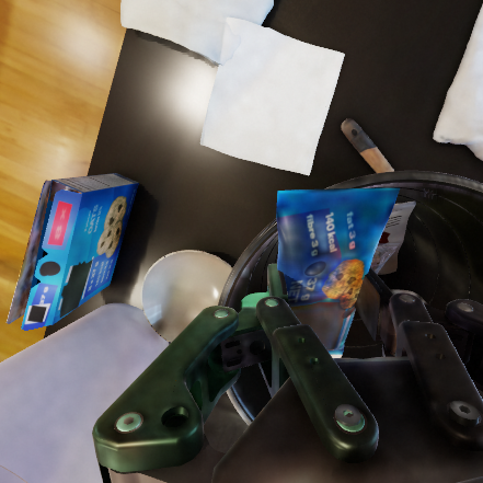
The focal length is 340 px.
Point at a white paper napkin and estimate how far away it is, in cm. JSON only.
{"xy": [260, 102], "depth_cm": 47.1}
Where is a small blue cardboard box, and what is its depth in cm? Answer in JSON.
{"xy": [96, 216], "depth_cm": 43.4}
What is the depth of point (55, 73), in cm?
119.9
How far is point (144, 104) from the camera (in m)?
0.49
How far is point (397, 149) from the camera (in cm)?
47.7
